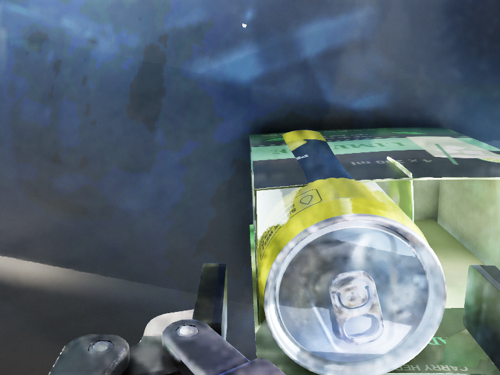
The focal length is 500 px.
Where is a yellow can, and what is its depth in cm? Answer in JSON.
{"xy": [340, 238], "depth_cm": 14.5}
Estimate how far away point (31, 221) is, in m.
0.299
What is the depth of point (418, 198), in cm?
29.0
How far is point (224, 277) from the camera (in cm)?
14.5
